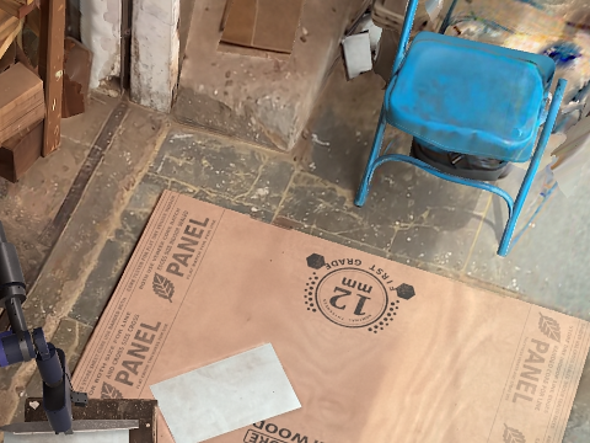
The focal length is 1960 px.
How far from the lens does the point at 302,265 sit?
202.88 inches

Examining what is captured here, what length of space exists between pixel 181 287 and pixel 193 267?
71 millimetres

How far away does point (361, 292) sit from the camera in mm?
5115

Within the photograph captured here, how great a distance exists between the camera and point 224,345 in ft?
16.344

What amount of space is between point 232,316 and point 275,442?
1.258 feet

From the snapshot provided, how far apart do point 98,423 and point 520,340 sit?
51.35 inches

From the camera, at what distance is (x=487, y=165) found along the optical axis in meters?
5.347

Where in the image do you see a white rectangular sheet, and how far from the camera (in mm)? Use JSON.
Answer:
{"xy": [199, 415], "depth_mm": 4851}

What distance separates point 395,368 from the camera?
4979 millimetres

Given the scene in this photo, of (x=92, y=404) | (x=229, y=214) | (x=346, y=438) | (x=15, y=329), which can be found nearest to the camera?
(x=15, y=329)

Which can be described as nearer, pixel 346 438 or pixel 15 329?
pixel 15 329

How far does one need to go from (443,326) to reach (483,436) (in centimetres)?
33.5

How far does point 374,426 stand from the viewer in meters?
4.871

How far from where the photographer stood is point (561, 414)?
4.932m

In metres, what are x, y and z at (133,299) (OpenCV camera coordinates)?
(-0.417, 0.201, 5.045)

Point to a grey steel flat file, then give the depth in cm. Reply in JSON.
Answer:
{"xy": [100, 423], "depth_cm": 423.8}

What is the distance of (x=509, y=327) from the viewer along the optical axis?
507.7 centimetres

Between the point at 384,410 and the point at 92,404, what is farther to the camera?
the point at 384,410

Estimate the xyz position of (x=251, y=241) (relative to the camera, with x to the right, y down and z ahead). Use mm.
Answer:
(-116, 54, 5186)
